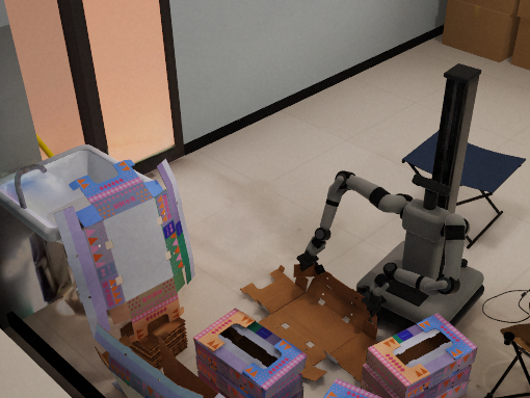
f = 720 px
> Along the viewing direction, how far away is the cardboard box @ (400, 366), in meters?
2.93
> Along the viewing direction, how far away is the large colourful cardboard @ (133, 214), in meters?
2.96
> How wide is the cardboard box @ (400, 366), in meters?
0.27
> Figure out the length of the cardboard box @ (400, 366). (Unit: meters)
0.41
